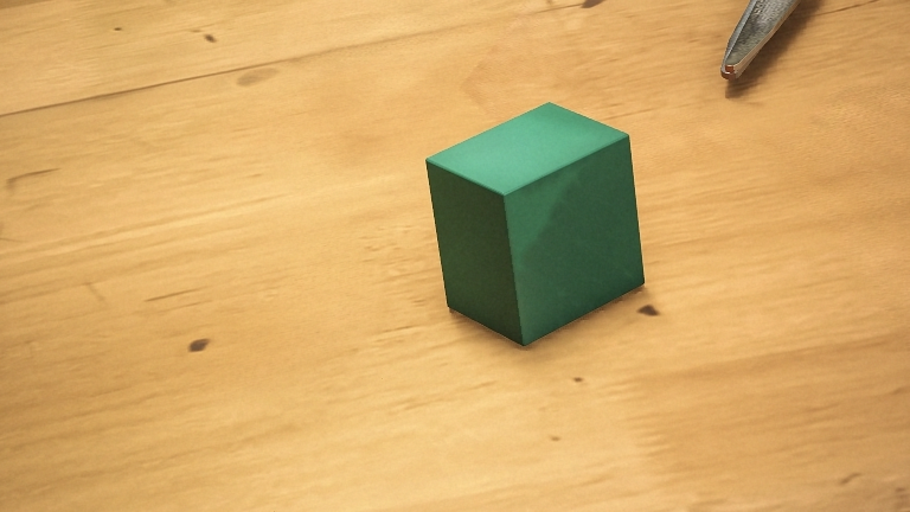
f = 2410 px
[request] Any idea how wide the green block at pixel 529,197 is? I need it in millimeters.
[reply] 41 millimeters
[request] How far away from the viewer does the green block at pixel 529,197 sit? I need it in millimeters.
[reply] 466 millimeters
